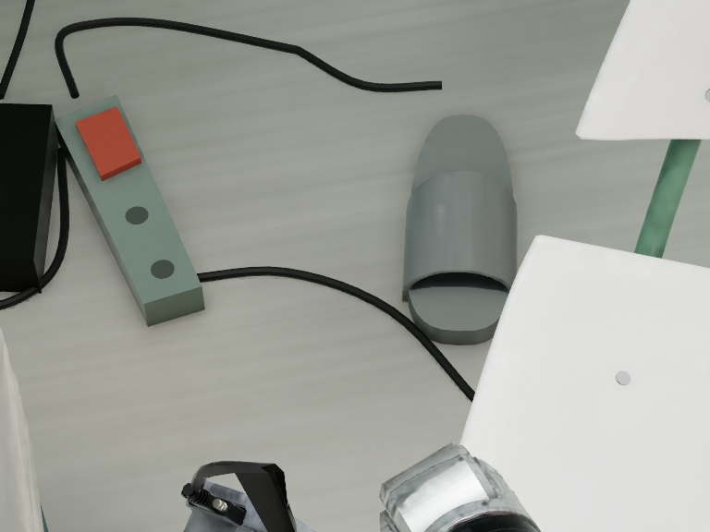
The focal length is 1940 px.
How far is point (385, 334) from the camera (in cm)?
178.7
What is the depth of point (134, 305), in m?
1.816
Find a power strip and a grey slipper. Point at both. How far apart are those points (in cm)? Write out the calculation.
Power strip: pixel (145, 252), depth: about 181.0 cm
Grey slipper: pixel (450, 306), depth: about 177.8 cm
Gap in the image plane: about 28.7 cm
Depth gap = 181.0 - 177.8 = 3.2 cm
Straight-line distance = sqrt(gap in the image plane^2 + depth gap^2) = sqrt(28.7^2 + 3.2^2) = 28.9 cm
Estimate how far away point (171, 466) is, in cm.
170.1
